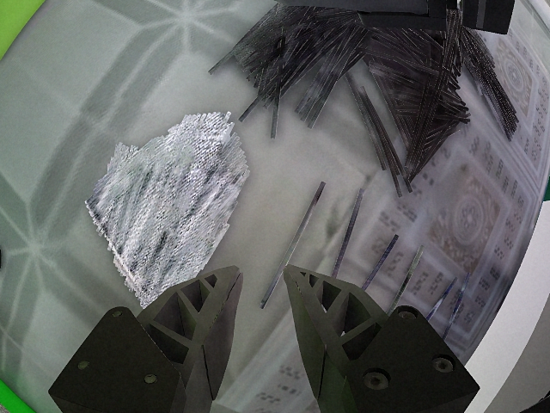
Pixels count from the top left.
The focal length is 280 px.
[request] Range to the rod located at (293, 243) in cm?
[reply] 21.9 cm
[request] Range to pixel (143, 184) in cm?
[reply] 20.1 cm
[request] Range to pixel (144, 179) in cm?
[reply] 20.1 cm
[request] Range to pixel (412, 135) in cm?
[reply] 22.7 cm
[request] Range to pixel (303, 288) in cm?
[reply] 9.0 cm
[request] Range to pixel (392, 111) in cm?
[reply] 22.7 cm
